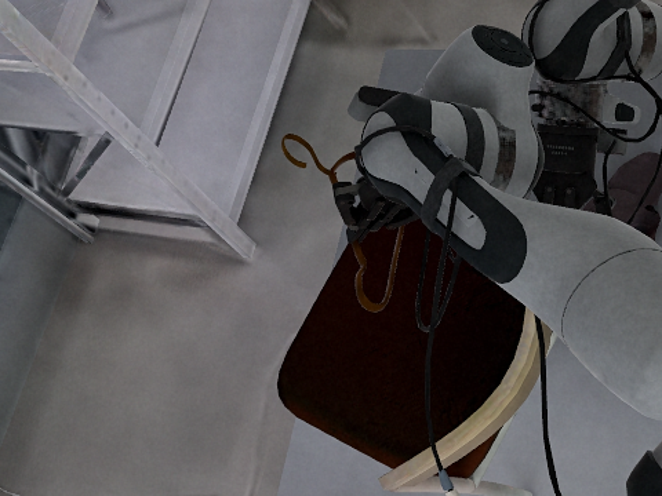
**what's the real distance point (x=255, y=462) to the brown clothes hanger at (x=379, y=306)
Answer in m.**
1.69 metres.

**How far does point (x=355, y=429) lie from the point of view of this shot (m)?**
1.52 metres.

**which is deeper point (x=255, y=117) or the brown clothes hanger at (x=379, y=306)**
Point (x=255, y=117).

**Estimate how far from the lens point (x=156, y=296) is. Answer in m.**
3.14 metres.

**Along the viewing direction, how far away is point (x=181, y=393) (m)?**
2.98 metres.

